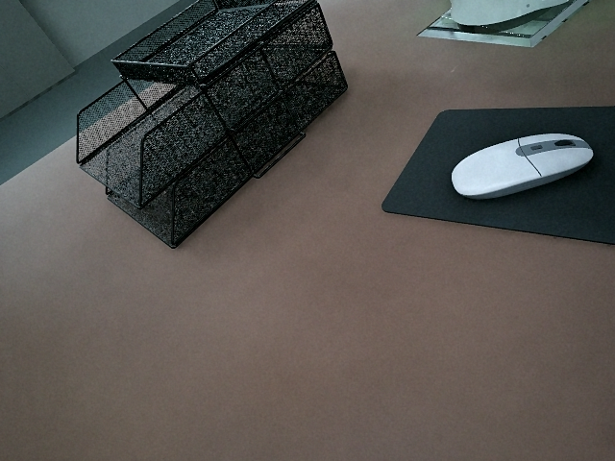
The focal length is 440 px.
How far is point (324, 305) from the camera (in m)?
0.380
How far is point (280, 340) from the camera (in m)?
0.373
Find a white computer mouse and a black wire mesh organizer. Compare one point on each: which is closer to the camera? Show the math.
White computer mouse: at (513, 165), depth ≈ 37.2 cm
Black wire mesh organizer: at (211, 78), depth ≈ 48.8 cm
Depths: 37.2 < 48.8
Answer: white computer mouse
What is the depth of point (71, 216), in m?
0.713
